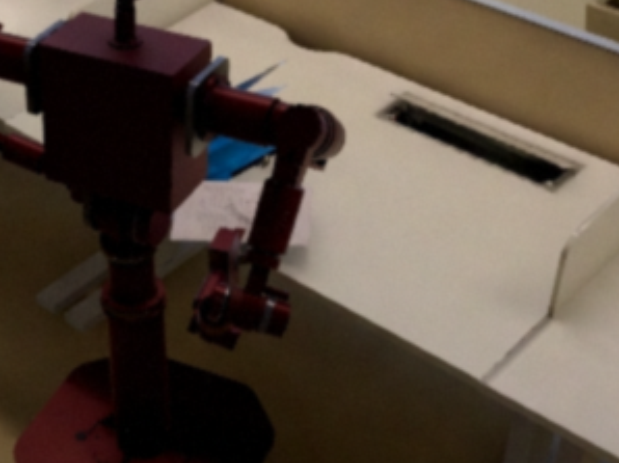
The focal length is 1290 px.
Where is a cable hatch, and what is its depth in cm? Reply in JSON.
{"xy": [553, 185], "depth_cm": 293.4}
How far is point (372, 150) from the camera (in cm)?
307.8
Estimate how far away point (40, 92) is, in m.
2.527
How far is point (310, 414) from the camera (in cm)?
344.8
